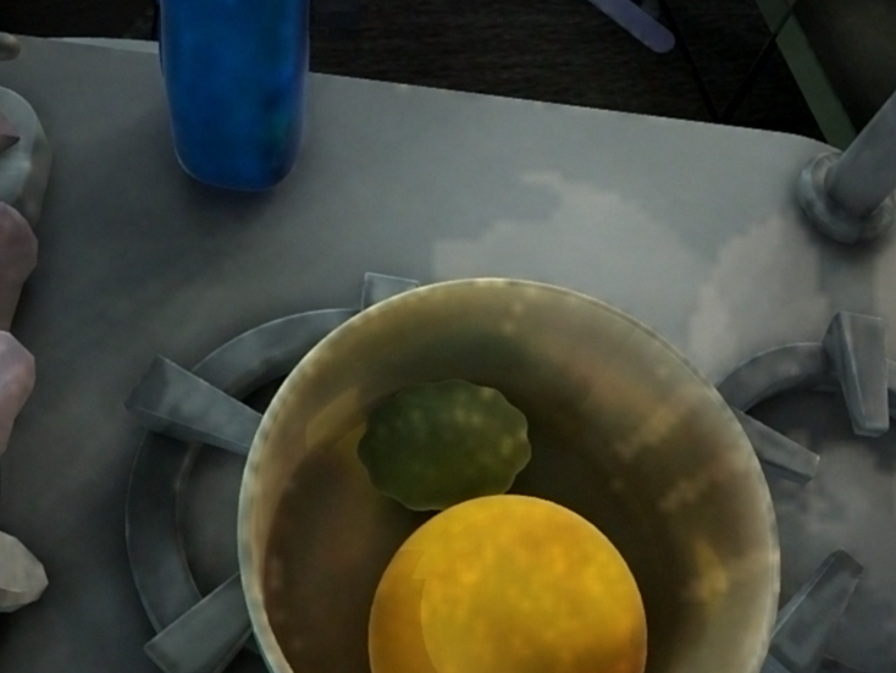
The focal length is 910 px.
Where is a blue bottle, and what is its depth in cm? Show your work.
Position in the image: (250, 29)
Endpoints: (160, 60), (308, 60)
Apparent size = 308 − 160 = 148 px
Real size ≈ 4.5 cm
Distance from the camera = focal length × real size / apparent size = 910 × 4.5 / 148 = 27.7 cm
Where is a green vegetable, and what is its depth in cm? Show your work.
Position in the image: (459, 424)
Endpoints: (363, 465), (526, 420)
Apparent size = √((526 − 363)² + (465 − 420)²) = 169 px
Real size ≈ 4.4 cm
Distance from the camera = focal length × real size / apparent size = 910 × 4.4 / 169 = 23.7 cm
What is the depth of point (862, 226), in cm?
37.3
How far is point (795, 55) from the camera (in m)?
1.79
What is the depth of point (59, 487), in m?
0.27
